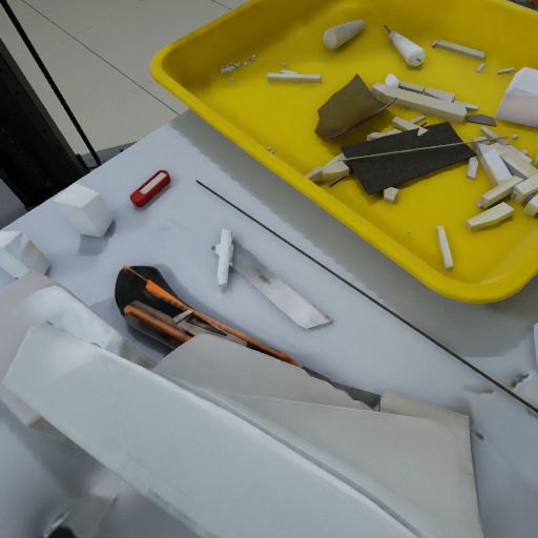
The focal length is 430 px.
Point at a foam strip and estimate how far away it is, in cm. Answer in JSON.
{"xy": [289, 78], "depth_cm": 40.4}
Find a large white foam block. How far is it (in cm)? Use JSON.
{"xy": [288, 464], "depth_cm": 15.2}
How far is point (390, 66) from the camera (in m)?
0.403
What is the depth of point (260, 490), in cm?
14.7
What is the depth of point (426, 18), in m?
0.423
